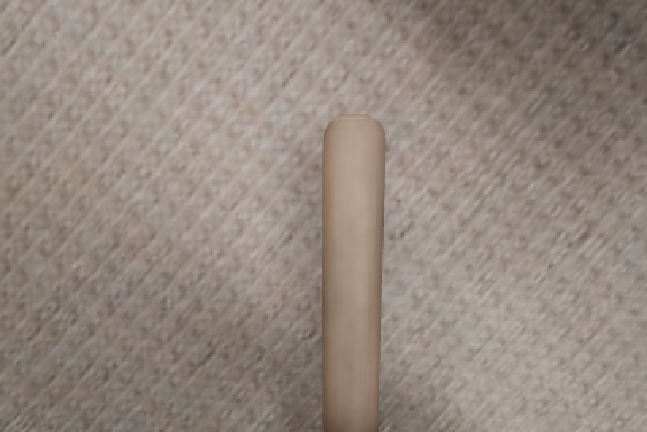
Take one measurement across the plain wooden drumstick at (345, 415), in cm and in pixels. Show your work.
Actual size ≈ 1.4 cm
Endpoints: (322, 415), (379, 415)
Size in the image = 379 - 322 = 57 px
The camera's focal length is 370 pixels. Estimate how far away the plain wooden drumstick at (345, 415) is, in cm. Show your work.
Distance = focal length · actual size / size in the image = 370 · 1.4 / 57 = 9.1 cm
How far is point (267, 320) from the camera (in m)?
0.146
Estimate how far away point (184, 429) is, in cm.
15.1
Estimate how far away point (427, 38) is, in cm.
13.3
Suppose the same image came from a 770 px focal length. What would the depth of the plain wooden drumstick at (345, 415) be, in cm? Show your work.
Distance = focal length · actual size / size in the image = 770 · 1.4 / 57 = 18.9 cm
